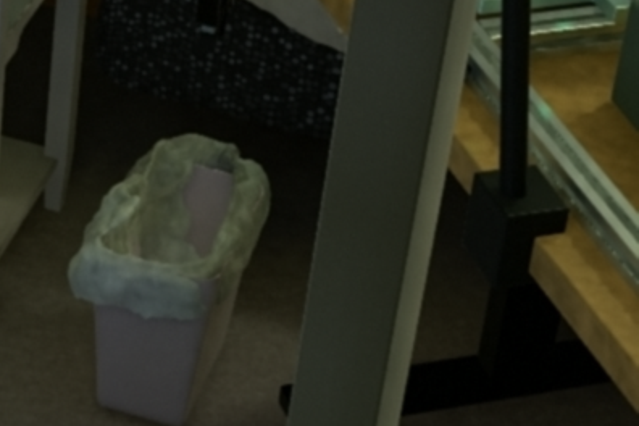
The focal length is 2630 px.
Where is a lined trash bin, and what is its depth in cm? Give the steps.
Location: (205, 228)
Edge pixels: (110, 408), (204, 137)
Size in pixels = sqrt((204 - 110)^2 + (408 - 137)^2) = 287 px
Physical size ≈ 37.3 cm
Depth = focal length * physical size / size in pixels = 2630 * 37.3 / 287 = 341.8 cm
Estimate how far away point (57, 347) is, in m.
3.539
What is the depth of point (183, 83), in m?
3.517
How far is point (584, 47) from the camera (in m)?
2.874
